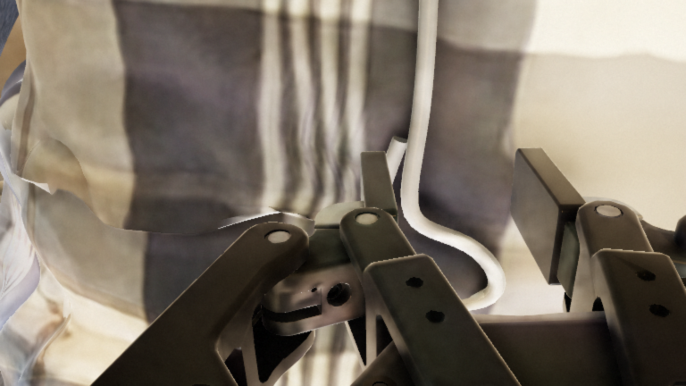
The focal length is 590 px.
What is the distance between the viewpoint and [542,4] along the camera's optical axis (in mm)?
210

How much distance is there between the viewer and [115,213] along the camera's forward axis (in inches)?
9.98

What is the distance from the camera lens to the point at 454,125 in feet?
0.723

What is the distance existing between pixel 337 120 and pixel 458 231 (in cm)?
6.3

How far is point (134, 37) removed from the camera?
22.7cm

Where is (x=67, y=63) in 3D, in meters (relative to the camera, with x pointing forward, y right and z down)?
(0.244, -0.114, -0.053)

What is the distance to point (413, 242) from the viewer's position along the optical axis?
0.237m

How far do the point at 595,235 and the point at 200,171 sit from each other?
0.174m

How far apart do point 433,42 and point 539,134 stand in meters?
0.057

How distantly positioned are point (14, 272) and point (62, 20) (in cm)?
26.8

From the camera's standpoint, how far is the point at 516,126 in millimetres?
226

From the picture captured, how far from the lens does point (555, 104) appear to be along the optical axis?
8.93 inches

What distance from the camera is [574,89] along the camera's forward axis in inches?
8.82

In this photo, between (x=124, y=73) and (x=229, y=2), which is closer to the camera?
(x=229, y=2)

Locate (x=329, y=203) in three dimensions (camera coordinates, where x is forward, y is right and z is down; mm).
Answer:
(236, -6, 4)

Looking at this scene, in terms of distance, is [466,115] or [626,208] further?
[466,115]

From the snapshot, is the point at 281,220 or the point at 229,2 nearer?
the point at 229,2
